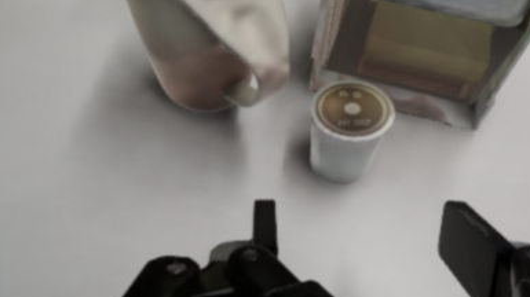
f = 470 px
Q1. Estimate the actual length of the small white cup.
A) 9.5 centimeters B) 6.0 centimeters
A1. B)

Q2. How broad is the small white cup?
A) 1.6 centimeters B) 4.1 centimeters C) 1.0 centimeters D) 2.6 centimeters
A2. B)

